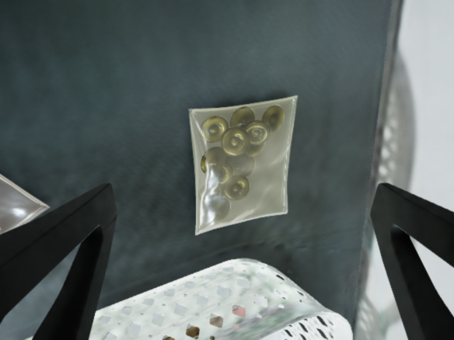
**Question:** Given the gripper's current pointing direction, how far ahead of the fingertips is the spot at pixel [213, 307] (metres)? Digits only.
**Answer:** 0.019

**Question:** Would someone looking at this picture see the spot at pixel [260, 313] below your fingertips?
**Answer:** yes

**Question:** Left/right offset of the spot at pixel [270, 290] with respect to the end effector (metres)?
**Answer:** right 0.018

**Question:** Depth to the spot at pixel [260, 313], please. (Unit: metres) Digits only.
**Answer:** 0.176

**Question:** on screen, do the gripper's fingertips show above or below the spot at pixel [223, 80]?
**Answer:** below

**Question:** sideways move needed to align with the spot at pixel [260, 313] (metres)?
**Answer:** right 0.011

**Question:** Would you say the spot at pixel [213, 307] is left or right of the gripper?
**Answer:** left

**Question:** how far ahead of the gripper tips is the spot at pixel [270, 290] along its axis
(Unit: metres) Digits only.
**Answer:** 0.027

